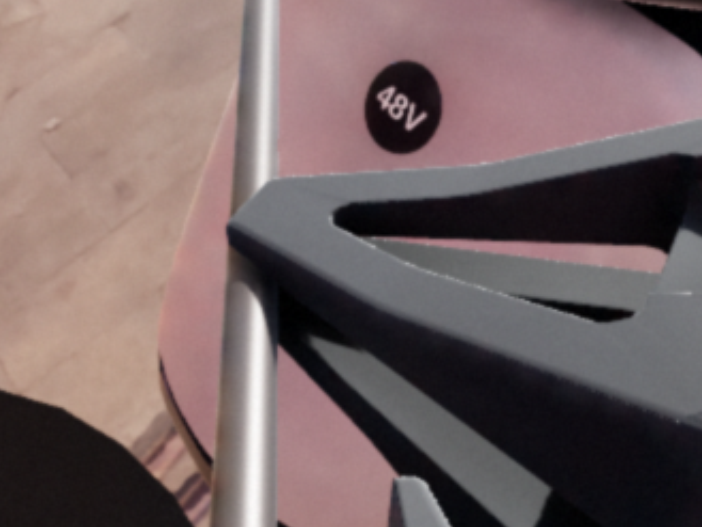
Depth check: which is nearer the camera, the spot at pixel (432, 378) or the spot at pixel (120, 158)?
the spot at pixel (432, 378)
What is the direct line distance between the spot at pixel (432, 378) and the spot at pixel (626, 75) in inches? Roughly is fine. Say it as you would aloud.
fourteen inches
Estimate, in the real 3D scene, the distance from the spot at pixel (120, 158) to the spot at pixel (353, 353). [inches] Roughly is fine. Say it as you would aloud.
seventy-five inches
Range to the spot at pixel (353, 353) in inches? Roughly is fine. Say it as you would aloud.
five inches
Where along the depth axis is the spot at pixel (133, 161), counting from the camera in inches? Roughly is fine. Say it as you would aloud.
seventy-seven inches
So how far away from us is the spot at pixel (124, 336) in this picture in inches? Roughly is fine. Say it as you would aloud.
sixty-six inches
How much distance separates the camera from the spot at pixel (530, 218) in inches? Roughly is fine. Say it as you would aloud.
six inches
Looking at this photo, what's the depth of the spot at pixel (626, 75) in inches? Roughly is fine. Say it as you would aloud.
eighteen inches
